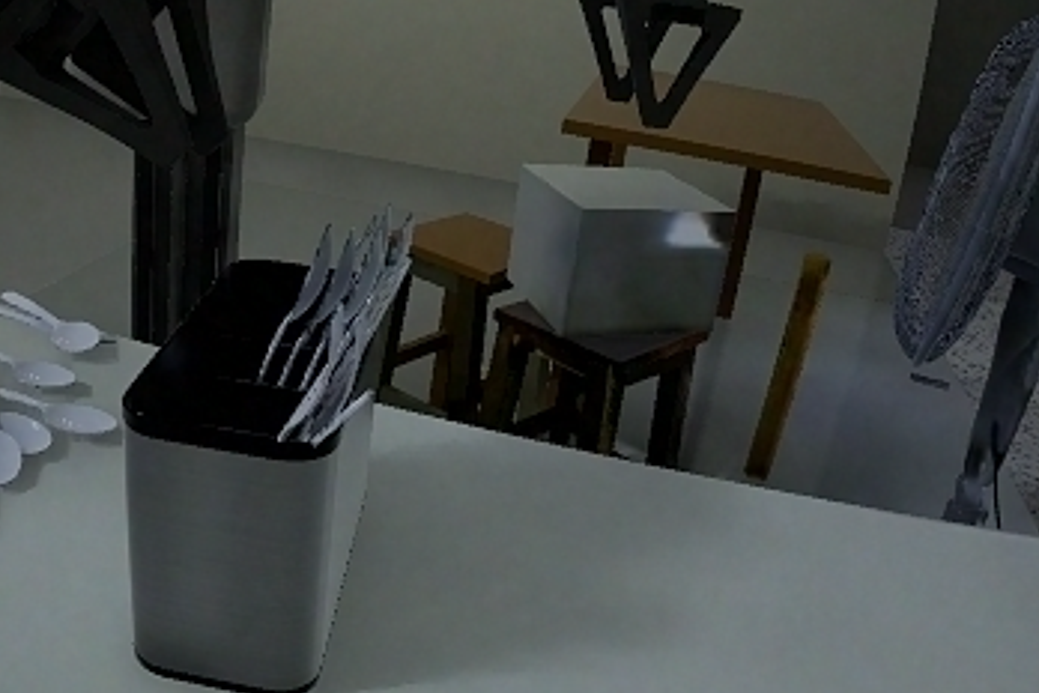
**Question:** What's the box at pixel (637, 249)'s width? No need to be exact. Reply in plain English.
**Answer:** Looks like 0.4 m.

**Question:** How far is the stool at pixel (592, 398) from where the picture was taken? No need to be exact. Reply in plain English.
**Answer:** It's 1.5 m away.

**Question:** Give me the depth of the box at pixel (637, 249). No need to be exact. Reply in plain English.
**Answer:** The box at pixel (637, 249) sits about 1.5 m away.

